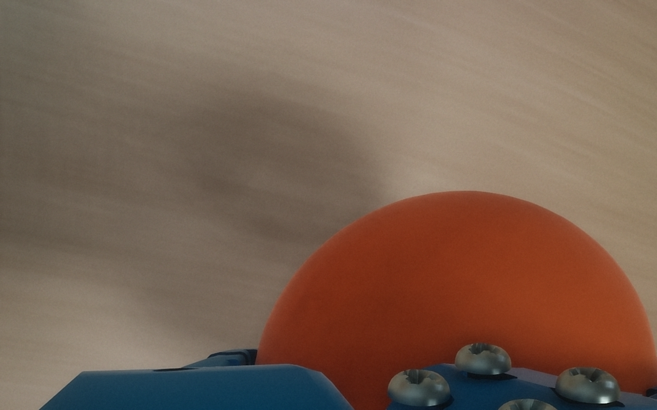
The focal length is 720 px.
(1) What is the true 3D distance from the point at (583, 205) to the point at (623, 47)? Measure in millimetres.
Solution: 51 millimetres
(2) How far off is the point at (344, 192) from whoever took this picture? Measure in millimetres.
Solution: 195 millimetres
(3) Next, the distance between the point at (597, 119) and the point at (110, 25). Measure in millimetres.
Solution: 149 millimetres
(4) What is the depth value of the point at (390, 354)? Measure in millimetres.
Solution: 105 millimetres
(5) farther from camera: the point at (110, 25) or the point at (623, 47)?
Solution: the point at (623, 47)
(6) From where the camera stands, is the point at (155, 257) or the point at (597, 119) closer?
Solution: the point at (155, 257)
